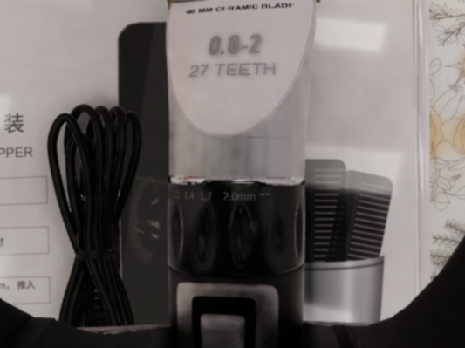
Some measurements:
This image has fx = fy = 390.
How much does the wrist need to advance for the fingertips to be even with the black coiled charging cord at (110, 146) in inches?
1.5
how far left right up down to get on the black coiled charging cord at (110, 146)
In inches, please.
left: 1.8 / up: 1.5
